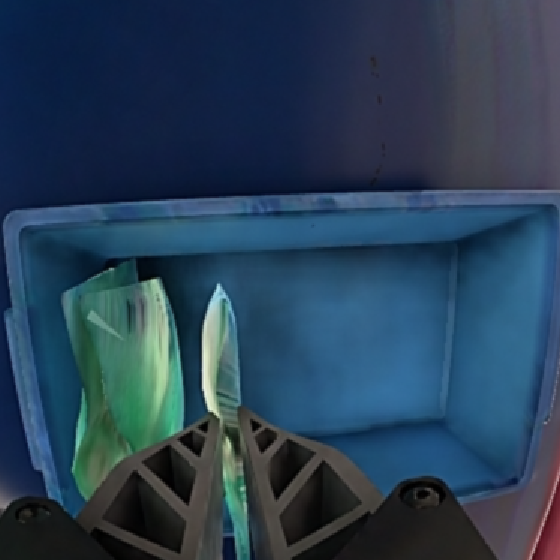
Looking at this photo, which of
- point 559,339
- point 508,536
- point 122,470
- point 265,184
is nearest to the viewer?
point 122,470

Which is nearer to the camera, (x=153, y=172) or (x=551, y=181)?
(x=153, y=172)

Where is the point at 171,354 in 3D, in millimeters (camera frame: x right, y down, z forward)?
(-29, 20, 137)

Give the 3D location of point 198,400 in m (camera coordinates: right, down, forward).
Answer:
(-0.028, 0.042, 0.174)

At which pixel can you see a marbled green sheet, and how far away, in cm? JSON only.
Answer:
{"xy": [225, 402], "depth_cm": 10.9}

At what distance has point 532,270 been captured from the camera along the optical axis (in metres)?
0.140

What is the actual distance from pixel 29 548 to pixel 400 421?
15.8 centimetres

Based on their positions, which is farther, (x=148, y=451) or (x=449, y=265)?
(x=449, y=265)

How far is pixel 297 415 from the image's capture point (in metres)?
0.180

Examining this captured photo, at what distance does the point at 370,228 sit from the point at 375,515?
9.6 centimetres

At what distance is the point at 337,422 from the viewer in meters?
0.183

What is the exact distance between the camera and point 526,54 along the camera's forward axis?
0.166 m

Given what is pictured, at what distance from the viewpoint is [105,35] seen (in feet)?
0.477

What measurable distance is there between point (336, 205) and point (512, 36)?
4.41 inches

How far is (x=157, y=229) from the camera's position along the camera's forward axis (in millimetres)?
124

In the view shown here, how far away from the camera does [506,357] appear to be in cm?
15.3

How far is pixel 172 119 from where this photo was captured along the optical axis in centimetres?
15.5

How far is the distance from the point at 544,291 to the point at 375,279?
0.188ft
